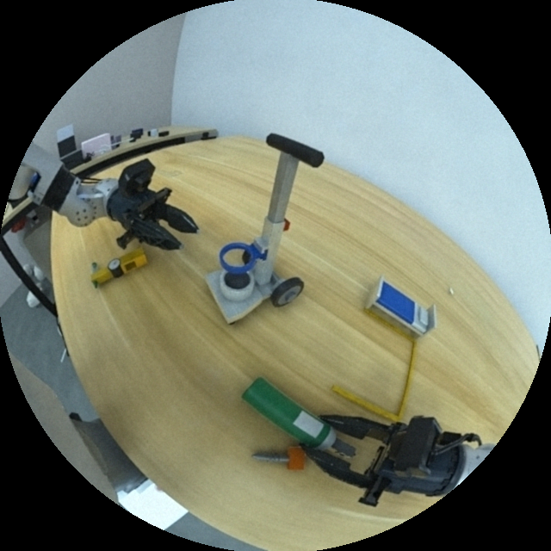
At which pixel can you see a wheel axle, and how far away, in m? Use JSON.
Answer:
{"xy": [283, 292], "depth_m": 0.218}

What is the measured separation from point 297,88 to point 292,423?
4.181ft

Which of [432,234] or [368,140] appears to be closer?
[432,234]

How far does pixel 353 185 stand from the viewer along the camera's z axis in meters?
0.687

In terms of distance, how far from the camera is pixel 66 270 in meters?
0.199

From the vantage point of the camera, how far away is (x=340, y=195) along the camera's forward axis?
1.864 feet

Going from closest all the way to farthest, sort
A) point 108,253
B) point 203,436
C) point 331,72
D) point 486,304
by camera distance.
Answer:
point 203,436, point 108,253, point 486,304, point 331,72

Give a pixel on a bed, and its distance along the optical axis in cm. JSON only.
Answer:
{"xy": [417, 314], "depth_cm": 24.5}

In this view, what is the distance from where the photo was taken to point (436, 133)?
0.461m

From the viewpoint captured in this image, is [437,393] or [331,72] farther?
[331,72]

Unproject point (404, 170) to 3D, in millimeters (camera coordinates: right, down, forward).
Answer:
(612, -497, 673)

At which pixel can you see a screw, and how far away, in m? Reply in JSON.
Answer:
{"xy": [295, 461], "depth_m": 0.121}

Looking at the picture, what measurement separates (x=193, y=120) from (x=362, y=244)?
1760mm

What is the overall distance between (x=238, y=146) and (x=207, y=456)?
3.484 feet

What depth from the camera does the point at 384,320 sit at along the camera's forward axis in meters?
0.262

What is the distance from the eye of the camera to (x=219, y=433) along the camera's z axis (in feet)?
0.454

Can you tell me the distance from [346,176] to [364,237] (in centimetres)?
52.3

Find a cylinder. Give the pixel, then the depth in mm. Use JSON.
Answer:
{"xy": [260, 394], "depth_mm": 146}

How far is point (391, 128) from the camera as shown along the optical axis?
1.923ft

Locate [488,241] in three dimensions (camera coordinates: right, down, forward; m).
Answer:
(1.075, -0.172, 0.521)

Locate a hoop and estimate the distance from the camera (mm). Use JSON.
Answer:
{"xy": [227, 248], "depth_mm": 198}

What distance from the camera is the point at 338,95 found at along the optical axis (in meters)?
0.614
